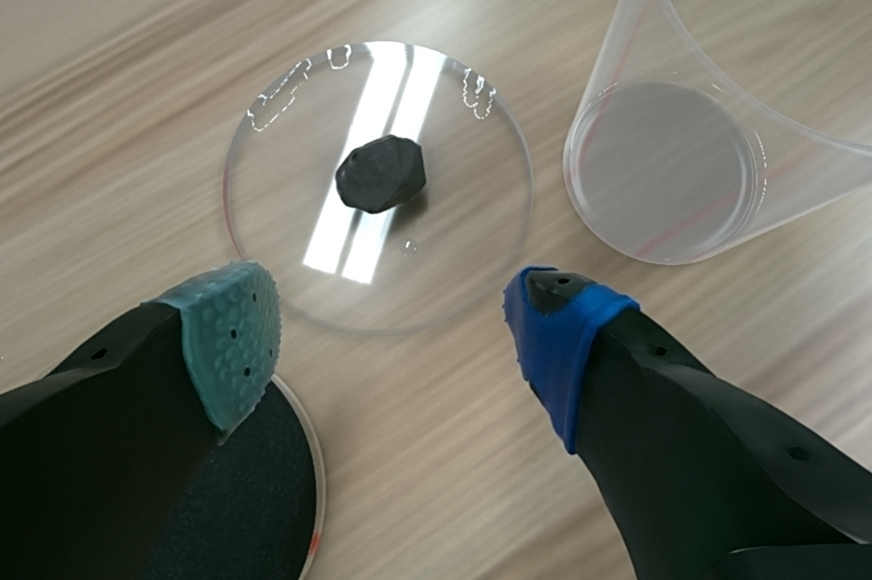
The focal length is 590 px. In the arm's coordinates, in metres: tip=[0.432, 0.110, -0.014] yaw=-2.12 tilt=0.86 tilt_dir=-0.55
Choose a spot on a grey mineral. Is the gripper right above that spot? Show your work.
Grey mineral: at (363, 173)
Going straight down, the gripper lands at: (408, 322)
Gap right in the picture: about -0.012 m
Gap up in the picture: about 0.041 m
Picture right, in the arm's axes = (cos(yaw), sin(yaw)) = (cos(-2.12), sin(-2.12)) = (-0.522, -0.853)
Picture up, in the arm's axes = (-sin(yaw), cos(yaw)) = (0.853, -0.522)
Move = gap right * picture right + gap up * picture up = -0.012 * (-0.522, -0.853) + 0.041 * (0.853, -0.522) = (0.041, -0.011) m
Goal = tip + move = (0.432, 0.110) + (0.041, -0.011) = (0.473, 0.099) m
Length of the move = sqrt(0.041^2 + (-0.011)^2) = 0.042 m
Lined up (within 0.02 m)? 0.042 >= 0.02, so no
